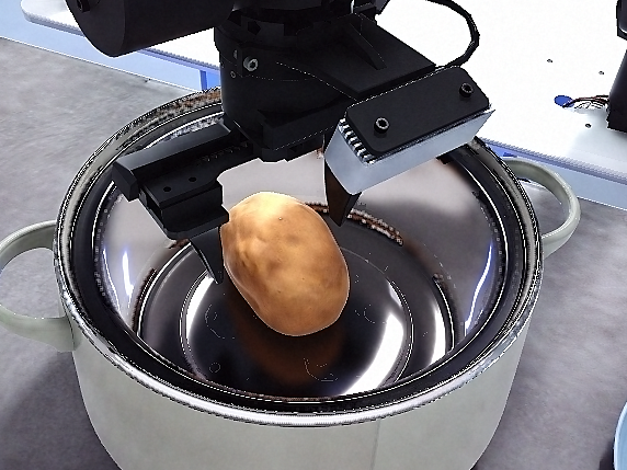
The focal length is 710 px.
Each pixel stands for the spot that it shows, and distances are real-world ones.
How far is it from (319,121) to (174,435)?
0.479ft

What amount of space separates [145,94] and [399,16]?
287 mm

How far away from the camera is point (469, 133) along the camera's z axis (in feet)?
0.949

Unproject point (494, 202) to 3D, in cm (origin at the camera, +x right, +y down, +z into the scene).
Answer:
(9.6, -1.7, 37.8)

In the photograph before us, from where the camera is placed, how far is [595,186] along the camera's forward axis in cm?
176.9

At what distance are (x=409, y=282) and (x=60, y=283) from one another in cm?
21.4

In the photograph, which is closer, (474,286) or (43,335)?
(43,335)

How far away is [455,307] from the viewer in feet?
1.396

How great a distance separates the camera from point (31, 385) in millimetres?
432

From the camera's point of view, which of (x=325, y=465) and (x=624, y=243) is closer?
(x=325, y=465)

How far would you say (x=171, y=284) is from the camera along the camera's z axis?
0.431 meters

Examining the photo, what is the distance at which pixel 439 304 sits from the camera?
43.2 centimetres

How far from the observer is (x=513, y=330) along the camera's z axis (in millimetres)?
306

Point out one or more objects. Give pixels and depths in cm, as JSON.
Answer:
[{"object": "potato", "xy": [280, 235], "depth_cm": 38.4}]

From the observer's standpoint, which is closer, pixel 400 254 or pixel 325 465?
pixel 325 465

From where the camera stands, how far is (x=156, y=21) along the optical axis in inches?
9.03

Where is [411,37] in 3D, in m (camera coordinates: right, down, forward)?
(0.101, -0.203, 0.732)

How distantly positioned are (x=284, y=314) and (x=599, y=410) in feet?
0.684
